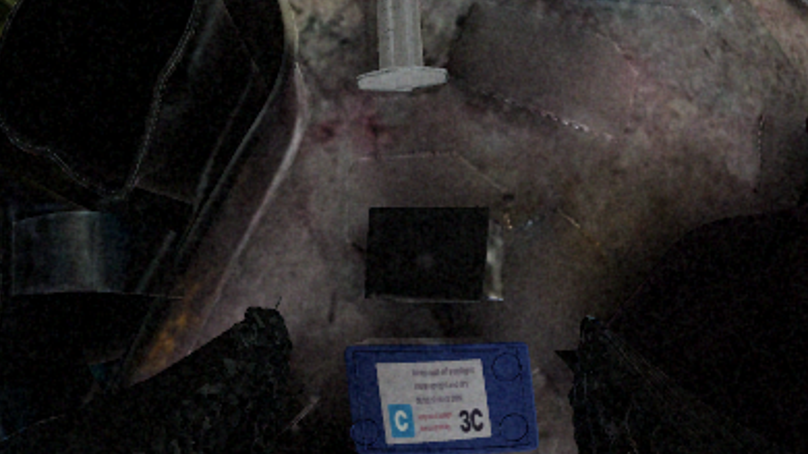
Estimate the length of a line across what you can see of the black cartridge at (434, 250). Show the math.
Physical span ≈ 2.5 cm
Edge pixels: (434, 207), (434, 302)
Span in pixels = 302 - 207 = 95 px
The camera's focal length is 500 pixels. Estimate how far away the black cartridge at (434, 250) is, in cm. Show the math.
Depth = focal length × physical span / span in pixels = 500 × 2.5 / 95 = 13.2 cm
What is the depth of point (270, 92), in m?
0.121
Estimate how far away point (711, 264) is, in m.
0.152
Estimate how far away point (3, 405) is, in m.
0.072
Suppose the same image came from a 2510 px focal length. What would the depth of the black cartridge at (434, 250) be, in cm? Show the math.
Depth = focal length × physical span / span in pixels = 2510 × 2.5 / 95 = 66.1 cm
